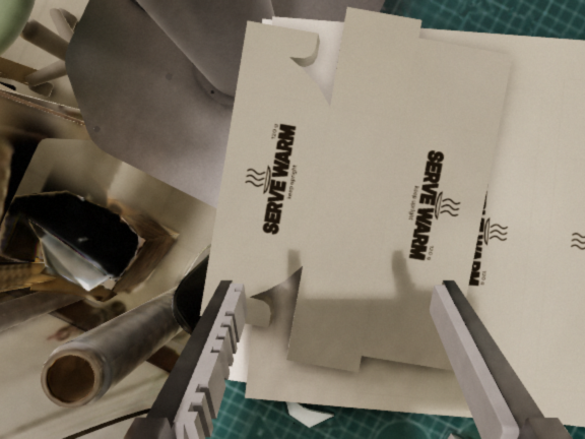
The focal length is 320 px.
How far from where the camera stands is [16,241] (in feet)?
2.909

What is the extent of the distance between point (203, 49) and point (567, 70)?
1.341 feet

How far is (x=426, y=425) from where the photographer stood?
24.2 centimetres

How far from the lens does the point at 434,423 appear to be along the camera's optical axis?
0.793ft

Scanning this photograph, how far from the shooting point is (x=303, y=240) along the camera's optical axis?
0.219 m

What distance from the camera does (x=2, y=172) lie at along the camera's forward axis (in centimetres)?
65.0

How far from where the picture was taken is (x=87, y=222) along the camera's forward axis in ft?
2.887

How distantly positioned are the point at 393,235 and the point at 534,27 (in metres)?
0.189

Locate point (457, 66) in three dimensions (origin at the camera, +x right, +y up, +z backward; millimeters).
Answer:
(110, 101, -204)

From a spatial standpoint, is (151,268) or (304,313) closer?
(304,313)

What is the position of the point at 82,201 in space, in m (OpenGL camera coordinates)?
(-0.524, 0.045, -0.880)

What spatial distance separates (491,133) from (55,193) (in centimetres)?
99.2

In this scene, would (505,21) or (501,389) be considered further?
(505,21)

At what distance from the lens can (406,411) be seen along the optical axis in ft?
0.747

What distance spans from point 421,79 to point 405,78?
11 mm

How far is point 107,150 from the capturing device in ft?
2.219
